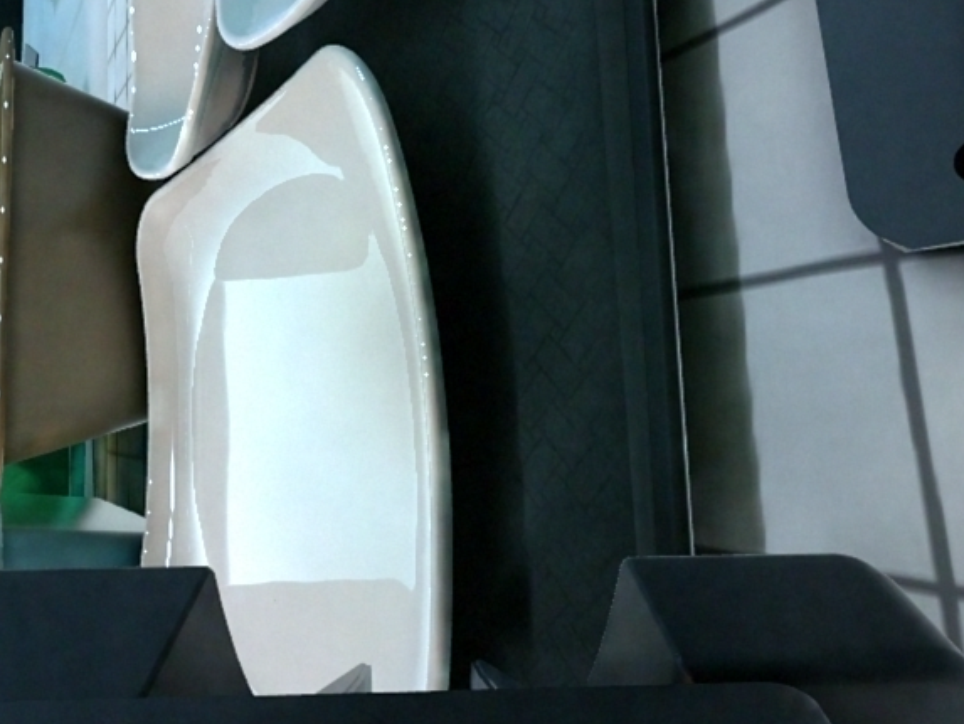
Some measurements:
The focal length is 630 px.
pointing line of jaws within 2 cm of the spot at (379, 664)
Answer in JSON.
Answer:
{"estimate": false}
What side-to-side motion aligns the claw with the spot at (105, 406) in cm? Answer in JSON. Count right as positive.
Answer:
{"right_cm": -15.9}
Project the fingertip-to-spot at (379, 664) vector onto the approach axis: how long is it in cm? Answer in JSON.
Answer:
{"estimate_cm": 2.8}
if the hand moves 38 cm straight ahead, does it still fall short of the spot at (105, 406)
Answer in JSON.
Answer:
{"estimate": false}
